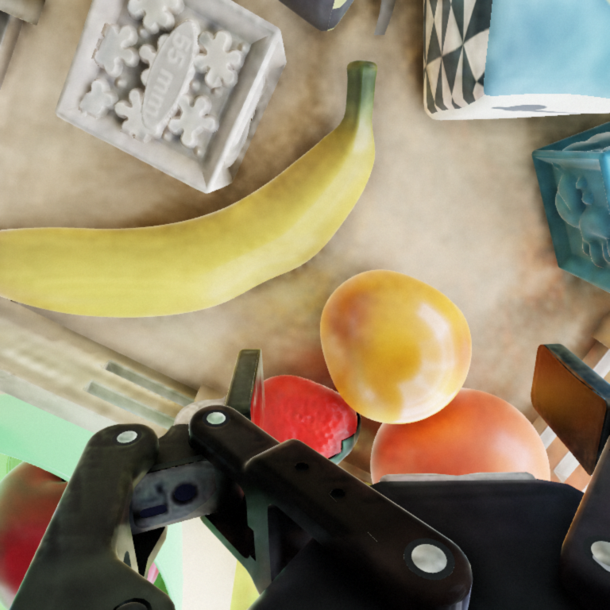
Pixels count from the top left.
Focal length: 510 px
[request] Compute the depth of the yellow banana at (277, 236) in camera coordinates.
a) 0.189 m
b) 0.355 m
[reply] a)
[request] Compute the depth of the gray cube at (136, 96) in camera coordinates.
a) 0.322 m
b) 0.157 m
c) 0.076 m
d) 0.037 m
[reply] b)
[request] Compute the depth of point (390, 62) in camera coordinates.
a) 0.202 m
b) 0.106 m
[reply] a)
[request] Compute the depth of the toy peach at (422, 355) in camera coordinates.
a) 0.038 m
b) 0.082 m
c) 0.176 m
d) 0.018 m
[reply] c)
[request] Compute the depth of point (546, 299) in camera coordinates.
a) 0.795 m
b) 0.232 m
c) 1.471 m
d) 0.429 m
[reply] b)
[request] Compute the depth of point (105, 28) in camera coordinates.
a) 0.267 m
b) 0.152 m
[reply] b)
